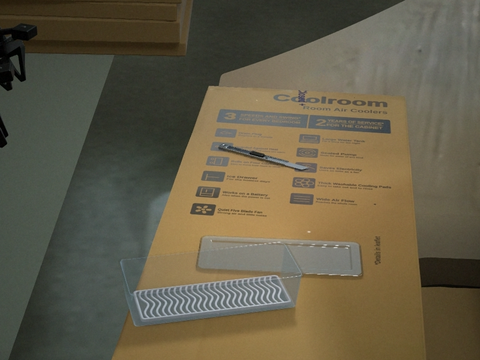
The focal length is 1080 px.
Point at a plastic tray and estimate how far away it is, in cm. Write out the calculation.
Position in the image: (162, 312)
Opposite edges: (124, 292), (302, 271)
Apparent span = √((302 − 124)² + (292 − 271)²) = 179 px
Actual span ≈ 29.6 cm
Distance = focal length × actual span / apparent span = 1080 × 29.6 / 179 = 178.6 cm
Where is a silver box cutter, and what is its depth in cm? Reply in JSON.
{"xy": [237, 150], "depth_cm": 228.9}
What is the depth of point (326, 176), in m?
2.197
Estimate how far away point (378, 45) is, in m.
3.569
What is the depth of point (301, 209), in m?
2.068
